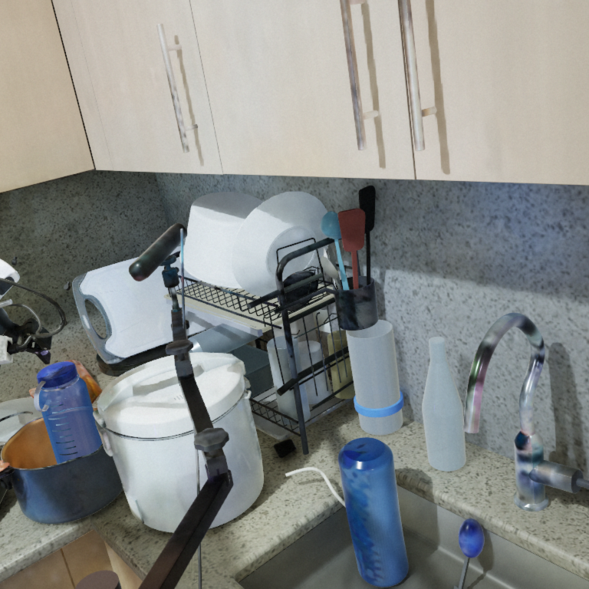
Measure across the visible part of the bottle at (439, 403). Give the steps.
Actual size ≈ 6.9 cm
Edge pixels: (421, 405), (461, 402)
Size in the image = √((461 - 421)² + (405 - 402)²) = 40 px
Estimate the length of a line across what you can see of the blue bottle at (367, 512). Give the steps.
Actual size ≈ 8.9 cm
Edge pixels: (347, 516), (399, 508)
Size in the image = √((399 - 347)² + (516 - 508)²) = 53 px
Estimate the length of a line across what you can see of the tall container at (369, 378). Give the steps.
Actual size ≈ 9.0 cm
Edge pixels: (353, 381), (398, 375)
Size in the image = √((398 - 353)² + (381 - 375)²) = 45 px
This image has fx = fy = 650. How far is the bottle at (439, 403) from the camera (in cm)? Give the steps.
Distance from the camera = focal length × actual size / size in the image = 650 × 6.9 / 40 = 112.1 cm
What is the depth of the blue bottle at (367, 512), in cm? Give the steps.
Distance from the camera = focal length × actual size / size in the image = 650 × 8.9 / 53 = 109.2 cm
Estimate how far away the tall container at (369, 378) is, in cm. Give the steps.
Distance from the camera = focal length × actual size / size in the image = 650 × 9.0 / 45 = 130.0 cm
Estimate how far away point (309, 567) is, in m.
1.17
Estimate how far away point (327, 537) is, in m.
1.19
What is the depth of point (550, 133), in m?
0.64
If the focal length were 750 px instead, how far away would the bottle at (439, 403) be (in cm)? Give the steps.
Distance from the camera = focal length × actual size / size in the image = 750 × 6.9 / 40 = 129.4 cm
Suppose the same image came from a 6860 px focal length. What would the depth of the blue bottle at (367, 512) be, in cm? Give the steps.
Distance from the camera = focal length × actual size / size in the image = 6860 × 8.9 / 53 = 1152.0 cm
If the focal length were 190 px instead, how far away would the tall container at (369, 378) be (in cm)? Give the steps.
Distance from the camera = focal length × actual size / size in the image = 190 × 9.0 / 45 = 38.0 cm
